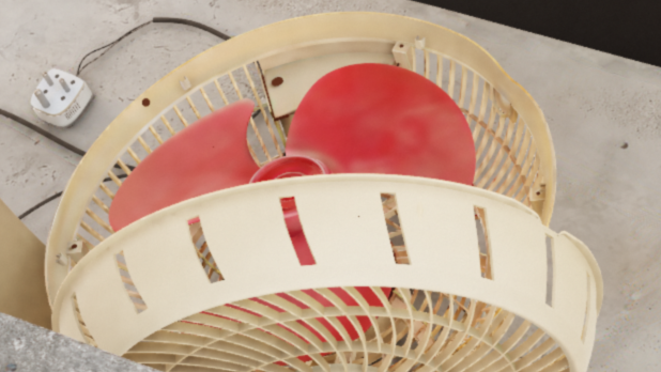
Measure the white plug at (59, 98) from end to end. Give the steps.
Actual size: about 4.7 cm
Edge pixels: (48, 122), (71, 74)
Apparent size = sqrt((71 - 48)^2 + (122 - 74)^2) = 53 px
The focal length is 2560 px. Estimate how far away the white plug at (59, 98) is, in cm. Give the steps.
Distance = focal length * actual size / apparent size = 2560 * 4.7 / 53 = 227.0 cm
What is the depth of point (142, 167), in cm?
200.9
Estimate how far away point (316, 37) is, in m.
2.08
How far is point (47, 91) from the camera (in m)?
2.26
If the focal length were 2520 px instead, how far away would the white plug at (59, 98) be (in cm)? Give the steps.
Distance = focal length * actual size / apparent size = 2520 * 4.7 / 53 = 223.5 cm
